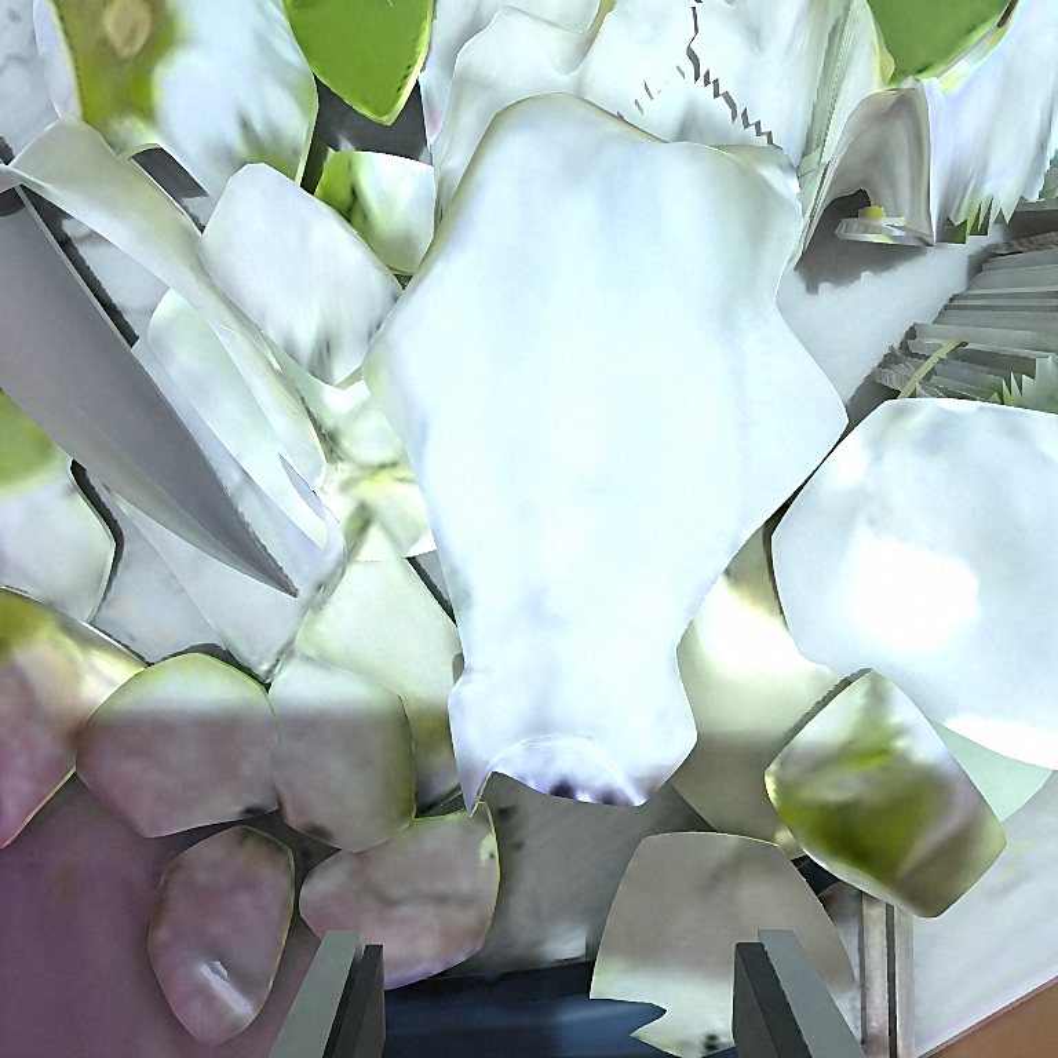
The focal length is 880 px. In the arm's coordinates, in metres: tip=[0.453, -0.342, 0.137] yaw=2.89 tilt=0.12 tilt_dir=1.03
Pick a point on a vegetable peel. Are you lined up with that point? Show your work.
Vegetable peel: at (208, 925)
Spot straight below the gripper: (559, 677)
Gap right in the picture: about -0.079 m
Gap up in the picture: about -0.059 m
Picture right, in the arm's axes = (cos(yaw), sin(yaw)) = (cos(2.89), sin(2.89)) = (-0.969, 0.249)
Picture up, in the arm's axes = (-sin(yaw), cos(yaw)) = (-0.249, -0.969)
Move = gap right * picture right + gap up * picture up = -0.079 * (-0.969, 0.249) + (-0.059) * (-0.249, -0.969) = (0.091, 0.037) m
Goal = tip + move = (0.453, -0.342) + (0.091, 0.037) = (0.544, -0.305) m
Length of the move = sqrt(0.091^2 + 0.037^2) = 0.098 m
Lined up (within 0.02 m)? 0.098 >= 0.02, so no
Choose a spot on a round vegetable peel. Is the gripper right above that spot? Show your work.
Round vegetable peel: at (171, 752)
Spot straight below the gripper: (559, 677)
Gap right in the picture: about -0.080 m
Gap up in the picture: about -0.013 m
Picture right, in the arm's axes = (cos(yaw), sin(yaw)) = (cos(2.89), sin(2.89)) = (-0.969, 0.249)
Picture up, in the arm's axes = (-sin(yaw), cos(yaw)) = (-0.249, -0.969)
Move = gap right * picture right + gap up * picture up = -0.080 * (-0.969, 0.249) + (-0.013) * (-0.249, -0.969) = (0.081, -0.007) m
Goal = tip + move = (0.453, -0.342) + (0.081, -0.007) = (0.534, -0.349) m
Length of the move = sqrt(0.081^2 + (-0.007)^2) = 0.081 m
Lined up (within 0.02 m)? 0.081 >= 0.02, so no
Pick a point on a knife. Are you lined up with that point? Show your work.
Knife: at (101, 401)
Spot straight below the gripper: (559, 677)
Gap right in the picture: about -0.084 m
Gap up in the picture: about 0.059 m
Picture right, in the arm's axes = (cos(yaw), sin(yaw)) = (cos(2.89), sin(2.89)) = (-0.969, 0.249)
Picture up, in the arm's axes = (-sin(yaw), cos(yaw)) = (-0.249, -0.969)
Move = gap right * picture right + gap up * picture up = -0.084 * (-0.969, 0.249) + 0.059 * (-0.249, -0.969) = (0.067, -0.078) m
Goal = tip + move = (0.453, -0.342) + (0.067, -0.078) = (0.520, -0.420) m
Length of the move = sqrt(0.067^2 + (-0.078)^2) = 0.103 m
Lined up (within 0.02 m)? 0.103 >= 0.02, so no
